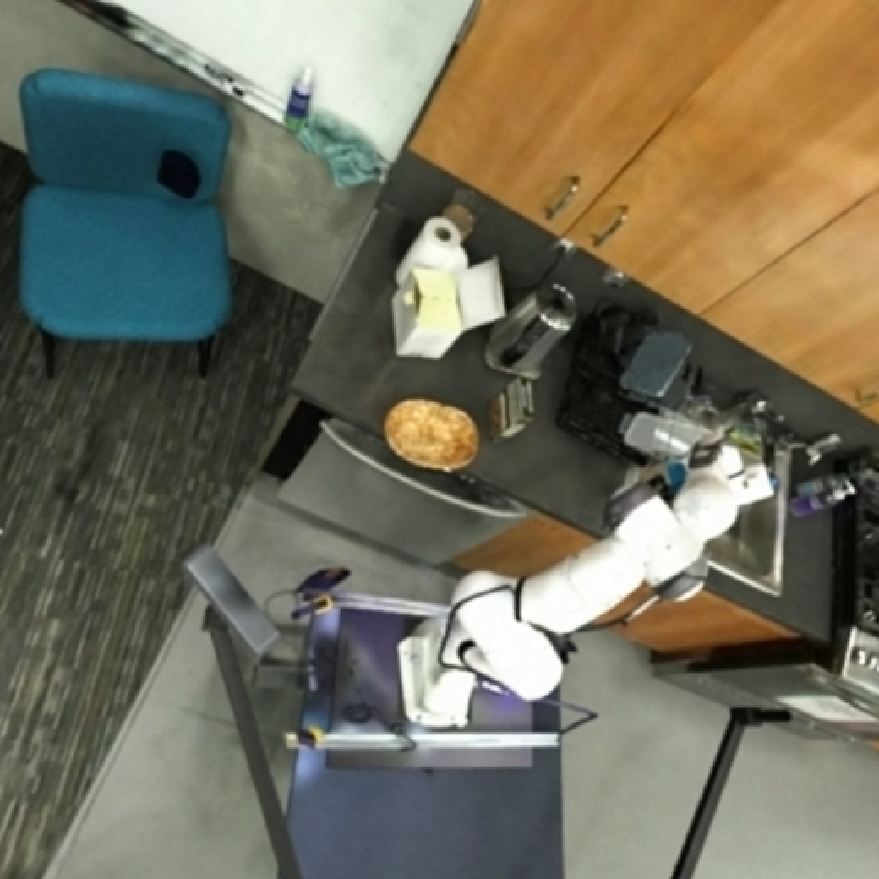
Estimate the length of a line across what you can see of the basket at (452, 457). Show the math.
Physical size ≈ 22.4 cm
Edge pixels: (385, 425), (478, 444)
Size in the image = √((478 - 385)² + (444 - 425)²) = 95 px
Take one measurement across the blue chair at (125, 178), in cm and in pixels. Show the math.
Physical size ≈ 64.7 cm
Edge pixels: (125, 79), (125, 339)
Size in the image = 339 - 79 = 260 px
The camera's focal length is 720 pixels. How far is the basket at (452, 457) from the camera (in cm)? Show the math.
Depth = focal length × physical size / size in the image = 720 × 22.4 / 95 = 169.8 cm
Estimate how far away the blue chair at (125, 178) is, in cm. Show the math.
Depth = focal length × physical size / size in the image = 720 × 64.7 / 260 = 179.2 cm
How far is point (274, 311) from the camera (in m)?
2.611
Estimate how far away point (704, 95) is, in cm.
111.0
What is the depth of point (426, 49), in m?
1.680
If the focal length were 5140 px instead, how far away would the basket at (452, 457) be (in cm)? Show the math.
Depth = focal length × physical size / size in the image = 5140 × 22.4 / 95 = 1212.0 cm
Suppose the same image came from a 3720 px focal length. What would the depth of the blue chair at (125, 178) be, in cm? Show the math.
Depth = focal length × physical size / size in the image = 3720 × 64.7 / 260 = 925.7 cm
